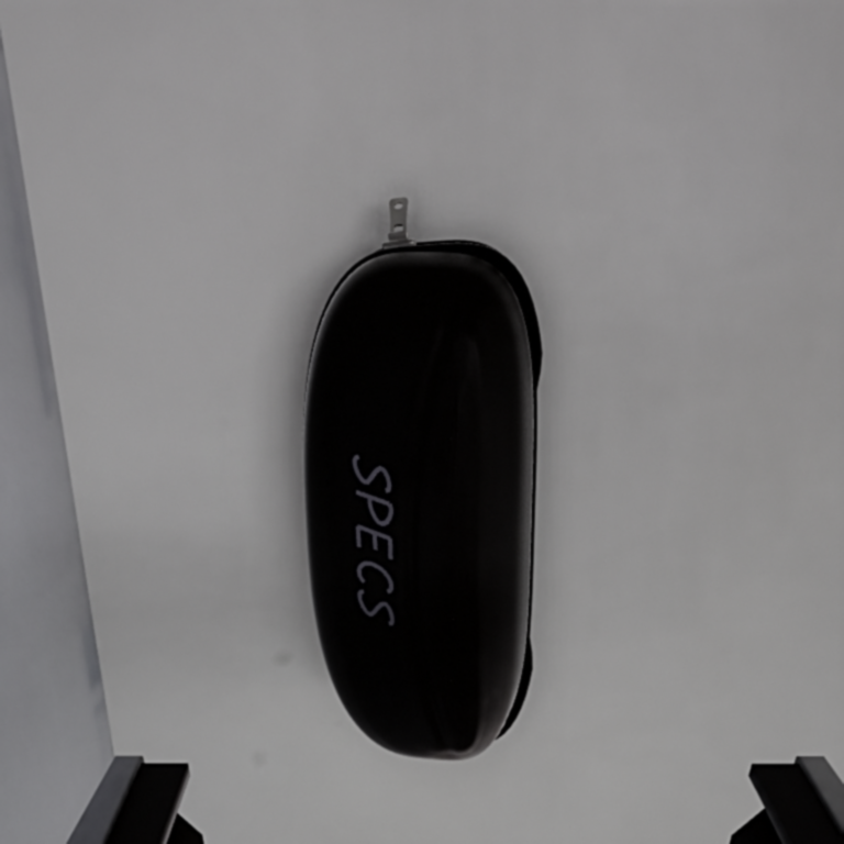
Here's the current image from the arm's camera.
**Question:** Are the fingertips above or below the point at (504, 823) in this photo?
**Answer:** Above.

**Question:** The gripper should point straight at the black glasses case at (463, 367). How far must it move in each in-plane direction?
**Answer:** Right 0.3 cm and up 4.7 cm.

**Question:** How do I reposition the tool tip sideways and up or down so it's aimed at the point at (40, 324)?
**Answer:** Left 14.3 cm and up 3.8 cm.

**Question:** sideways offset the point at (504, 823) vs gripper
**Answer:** Right 2.7 cm.

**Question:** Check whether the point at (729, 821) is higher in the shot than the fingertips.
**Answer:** No.

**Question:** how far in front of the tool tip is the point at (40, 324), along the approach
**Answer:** 13.7 cm.

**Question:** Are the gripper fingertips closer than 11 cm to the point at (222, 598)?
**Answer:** No.

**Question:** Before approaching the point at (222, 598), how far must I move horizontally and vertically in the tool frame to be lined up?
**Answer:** Left 8.6 cm and down 6.7 cm.

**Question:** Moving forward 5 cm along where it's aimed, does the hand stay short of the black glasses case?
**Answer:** Yes.

